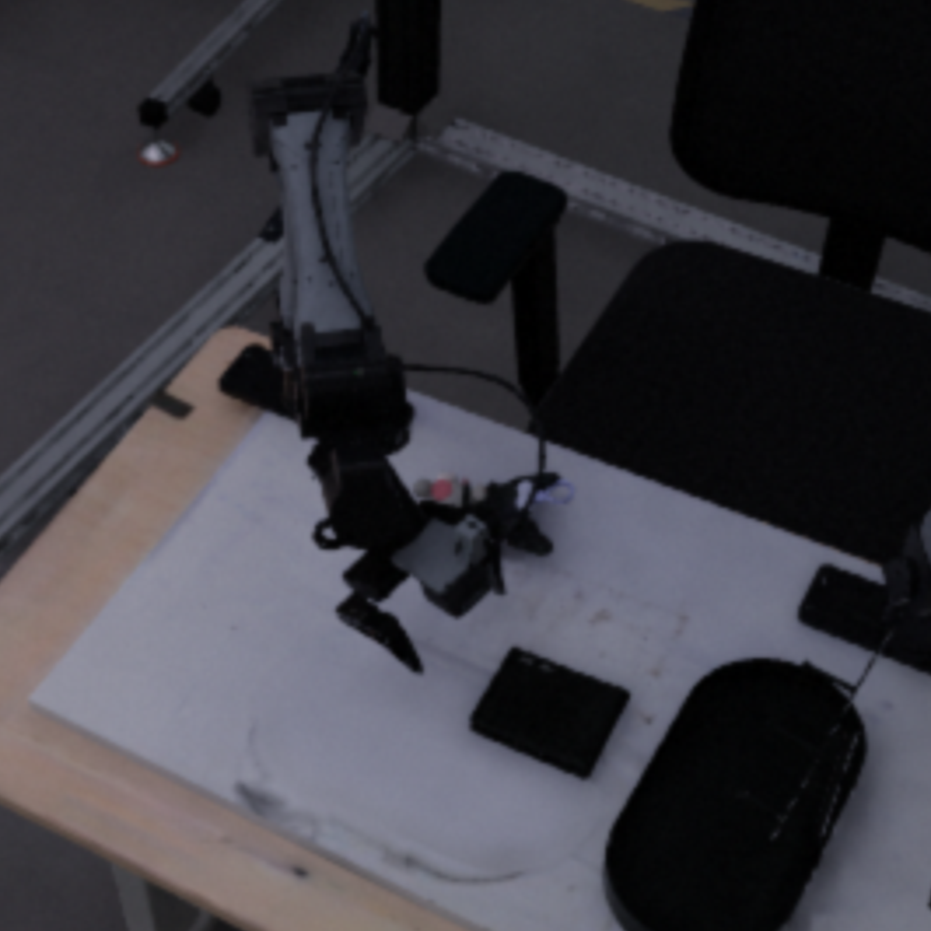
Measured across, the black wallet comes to 0.1 meters.
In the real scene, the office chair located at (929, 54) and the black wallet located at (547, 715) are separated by 0.9 meters, point to point.
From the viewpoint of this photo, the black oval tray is 1.4 meters away.
